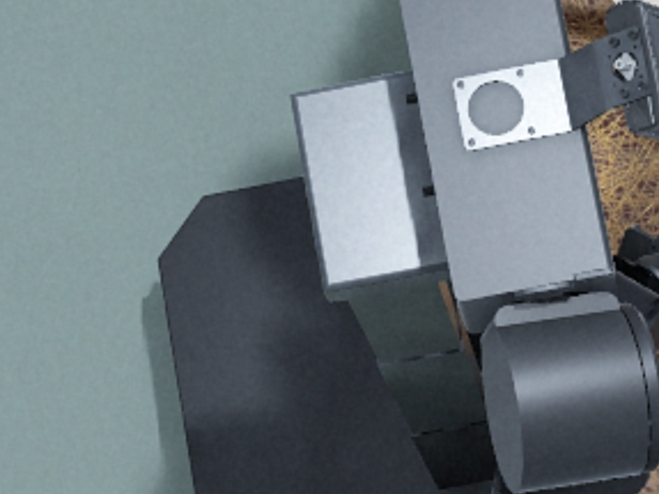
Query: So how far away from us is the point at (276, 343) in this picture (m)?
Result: 3.20 m
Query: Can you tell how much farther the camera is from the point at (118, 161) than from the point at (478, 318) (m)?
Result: 1.45 m
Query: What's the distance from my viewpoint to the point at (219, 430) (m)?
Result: 3.18 m
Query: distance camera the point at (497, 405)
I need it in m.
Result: 2.05 m
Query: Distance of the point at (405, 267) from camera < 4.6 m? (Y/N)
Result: Y
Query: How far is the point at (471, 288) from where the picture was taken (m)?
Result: 2.00 m
